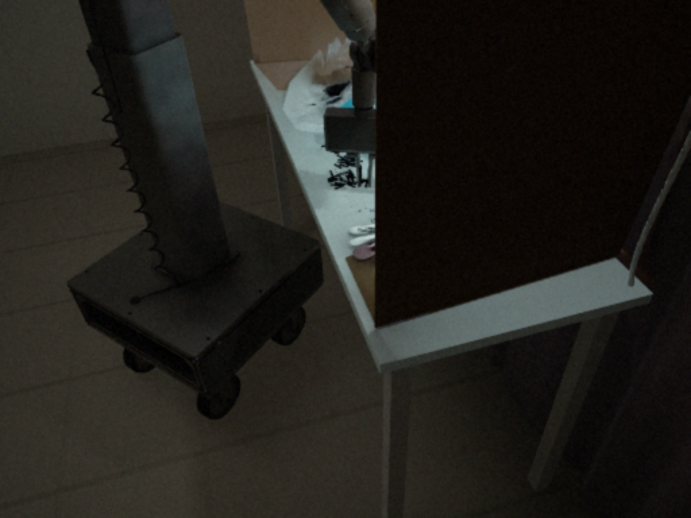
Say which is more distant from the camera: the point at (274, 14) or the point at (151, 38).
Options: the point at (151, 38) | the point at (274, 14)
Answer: the point at (274, 14)
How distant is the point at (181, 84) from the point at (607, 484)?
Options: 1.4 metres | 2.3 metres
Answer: 1.4 metres
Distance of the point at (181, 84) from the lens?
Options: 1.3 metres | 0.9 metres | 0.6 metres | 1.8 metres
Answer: 1.3 metres
